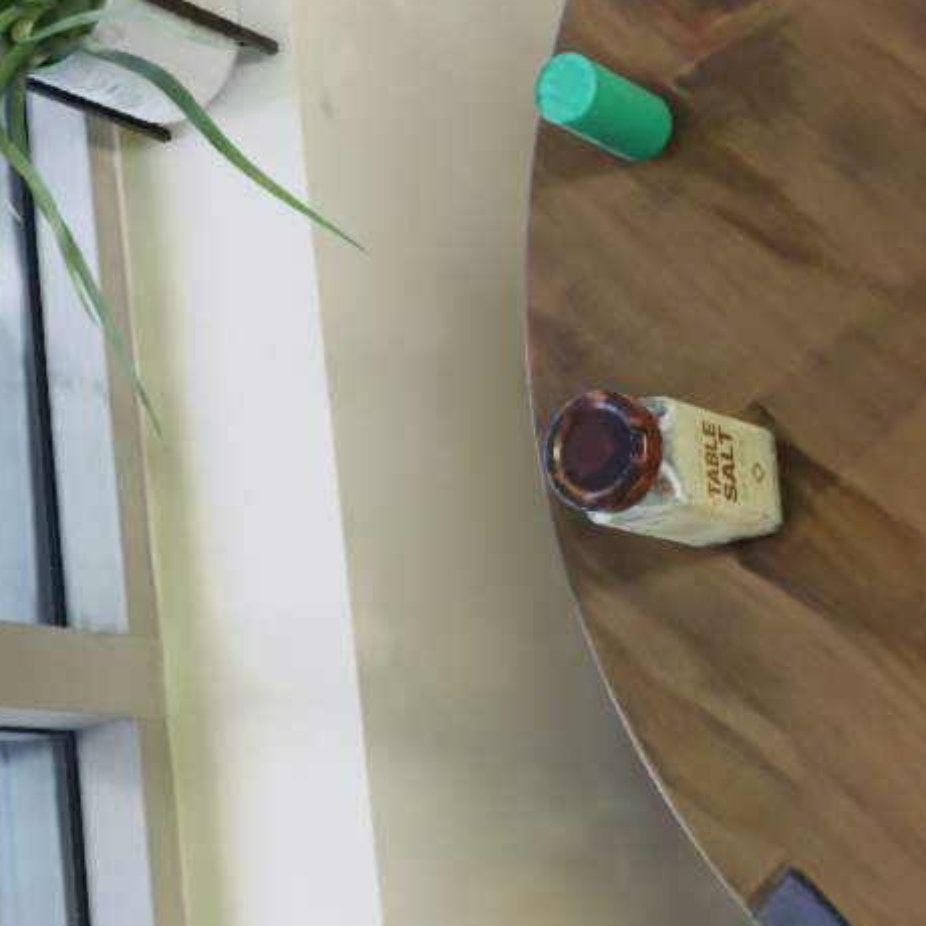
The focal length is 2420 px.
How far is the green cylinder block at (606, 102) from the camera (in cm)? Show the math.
True size ~ 2.8 cm
Edges: (588, 139), (619, 76)
Size in pixels = sqrt((619 - 588)**2 + (139 - 76)**2) = 70 px
Depth = focal length * true size / size in pixels = 2420 * 2.8 / 70 = 96.8 cm
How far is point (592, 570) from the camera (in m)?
1.003
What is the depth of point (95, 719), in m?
1.330
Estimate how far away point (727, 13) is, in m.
1.002
